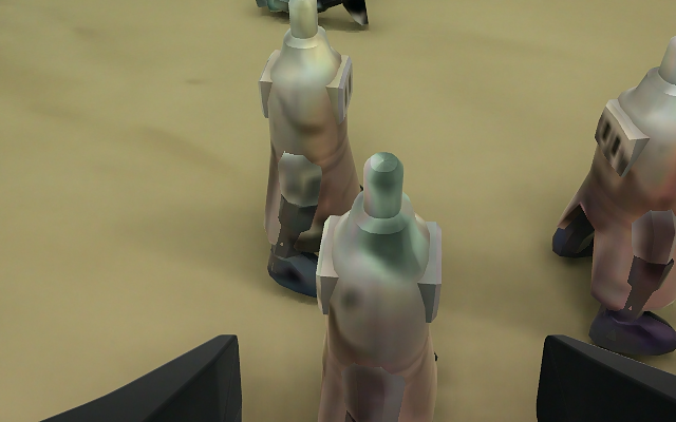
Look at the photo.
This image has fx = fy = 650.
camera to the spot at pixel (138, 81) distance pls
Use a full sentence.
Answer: Seen from the camera, the spot at pixel (138, 81) lies at a depth of 217 mm.
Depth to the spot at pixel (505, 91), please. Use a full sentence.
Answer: The distance from the camera to the spot at pixel (505, 91) is 212 mm.
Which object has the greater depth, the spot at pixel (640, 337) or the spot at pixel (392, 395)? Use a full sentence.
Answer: As for the spot at pixel (640, 337) and the spot at pixel (392, 395), the farther away is the spot at pixel (640, 337).
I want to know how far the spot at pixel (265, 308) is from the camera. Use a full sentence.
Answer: Along the camera's viewing axis, the spot at pixel (265, 308) is 143 mm out.
